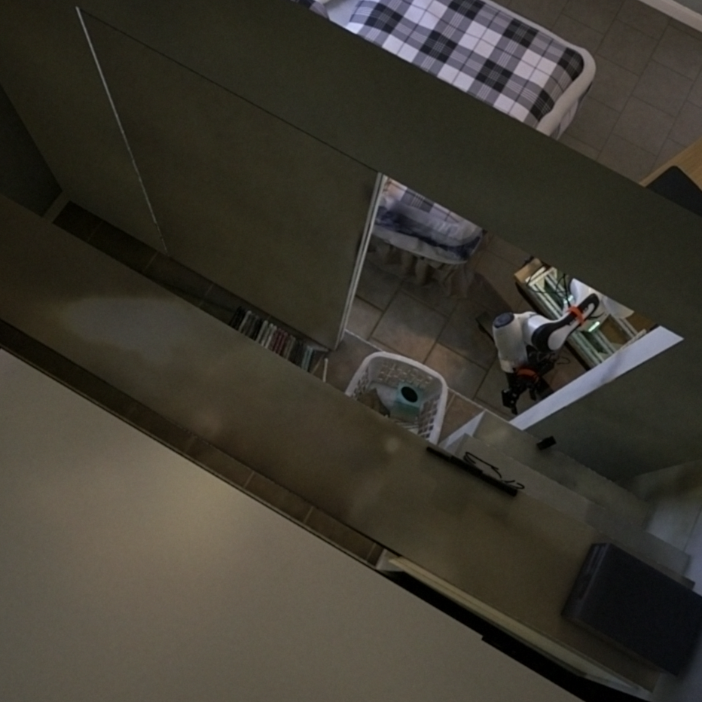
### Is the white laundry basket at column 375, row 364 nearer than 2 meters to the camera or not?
no

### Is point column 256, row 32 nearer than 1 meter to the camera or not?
no

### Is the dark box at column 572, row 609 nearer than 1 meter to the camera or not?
no

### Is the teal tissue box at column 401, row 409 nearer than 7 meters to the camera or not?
yes

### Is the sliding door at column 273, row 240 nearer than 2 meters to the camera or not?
no

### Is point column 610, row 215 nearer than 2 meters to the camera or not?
yes

